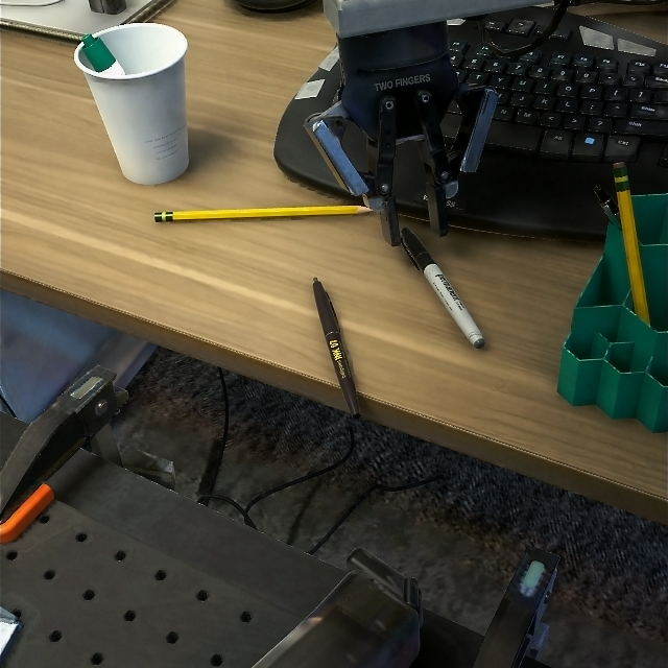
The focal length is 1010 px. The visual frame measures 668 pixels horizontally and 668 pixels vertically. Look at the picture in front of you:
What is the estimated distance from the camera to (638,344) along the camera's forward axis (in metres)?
0.619

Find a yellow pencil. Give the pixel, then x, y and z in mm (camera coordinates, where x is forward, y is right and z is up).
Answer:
[172,216], at (806, -128, 94)

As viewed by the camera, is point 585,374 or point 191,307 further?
point 191,307

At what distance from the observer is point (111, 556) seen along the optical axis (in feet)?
1.684

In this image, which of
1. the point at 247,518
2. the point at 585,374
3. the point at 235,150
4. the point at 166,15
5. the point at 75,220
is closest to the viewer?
the point at 585,374

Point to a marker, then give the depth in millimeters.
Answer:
(459, 318), 693 millimeters

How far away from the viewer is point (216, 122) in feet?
3.006

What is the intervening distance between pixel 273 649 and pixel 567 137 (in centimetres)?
50.8

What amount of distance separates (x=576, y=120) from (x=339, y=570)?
17.66 inches

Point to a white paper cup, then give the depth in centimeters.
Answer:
(146, 143), 81.8 centimeters

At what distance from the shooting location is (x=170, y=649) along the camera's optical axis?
0.473 meters

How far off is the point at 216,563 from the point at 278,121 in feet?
1.633

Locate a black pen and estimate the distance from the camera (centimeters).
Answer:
(331, 330), 69.1 centimeters

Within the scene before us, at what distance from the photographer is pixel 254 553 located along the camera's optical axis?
1.719 ft

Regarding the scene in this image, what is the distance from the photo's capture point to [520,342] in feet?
2.253

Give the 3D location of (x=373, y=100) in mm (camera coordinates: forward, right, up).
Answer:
(683, 26, 158)

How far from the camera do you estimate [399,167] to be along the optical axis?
80.2cm

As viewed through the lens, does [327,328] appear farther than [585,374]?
Yes

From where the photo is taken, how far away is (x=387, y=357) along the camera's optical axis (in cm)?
68.5

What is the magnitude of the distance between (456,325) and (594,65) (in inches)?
11.59

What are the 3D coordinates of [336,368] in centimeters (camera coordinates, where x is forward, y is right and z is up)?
(66.8, 0.2, -2.3)
